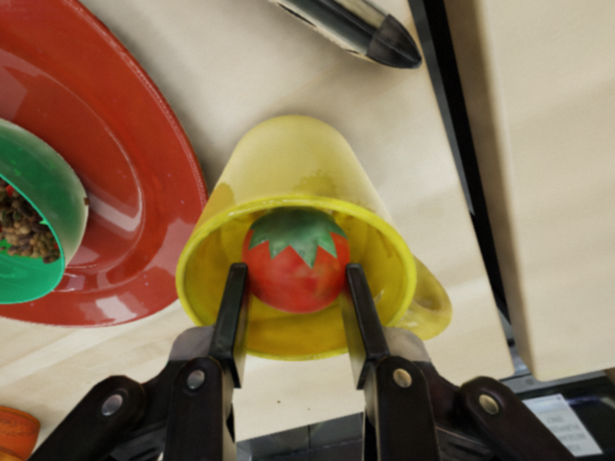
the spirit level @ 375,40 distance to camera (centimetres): 10.7
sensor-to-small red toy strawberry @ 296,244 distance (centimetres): 9.5
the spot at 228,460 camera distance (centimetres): 6.2
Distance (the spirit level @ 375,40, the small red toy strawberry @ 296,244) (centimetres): 8.5
